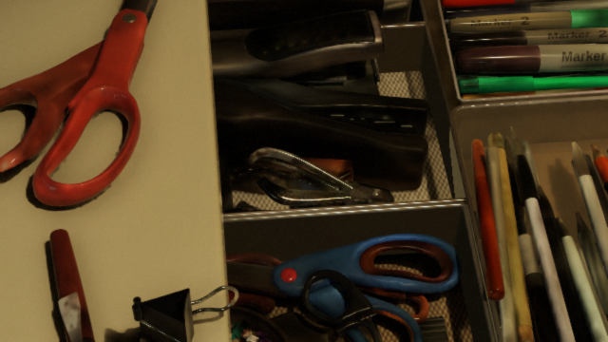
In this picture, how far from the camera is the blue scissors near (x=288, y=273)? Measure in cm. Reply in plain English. Roughly 71.8 centimetres from the viewpoint.
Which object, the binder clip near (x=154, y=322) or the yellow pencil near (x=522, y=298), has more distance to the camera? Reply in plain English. The farther one is the yellow pencil.
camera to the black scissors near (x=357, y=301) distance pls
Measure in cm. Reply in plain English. That's 70.5 centimetres.
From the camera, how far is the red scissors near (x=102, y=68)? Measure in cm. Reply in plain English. Estimated at 56.8 centimetres.
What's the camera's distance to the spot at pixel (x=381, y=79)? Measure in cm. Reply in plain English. Around 85.6 centimetres.
